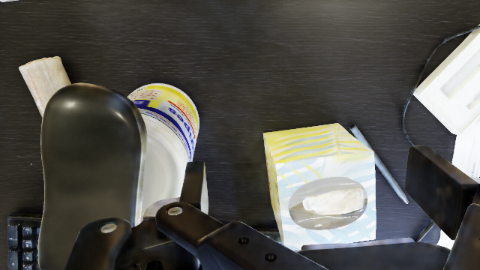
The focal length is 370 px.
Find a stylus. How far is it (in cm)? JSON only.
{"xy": [390, 178], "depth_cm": 55.3}
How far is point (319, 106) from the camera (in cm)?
52.6
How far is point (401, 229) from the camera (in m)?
0.590
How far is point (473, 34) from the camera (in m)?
0.500
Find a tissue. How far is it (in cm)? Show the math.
Location: (320, 206)
Edge pixels: (303, 207), (363, 198)
Apparent size = sqrt((363 - 303)^2 + (207 - 198)^2) = 61 px
Real size ≈ 7.0 cm
Depth = focal length * real size / apparent size = 370 * 7.0 / 61 = 42.5 cm
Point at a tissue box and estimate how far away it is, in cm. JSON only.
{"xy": [323, 171], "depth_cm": 41.3}
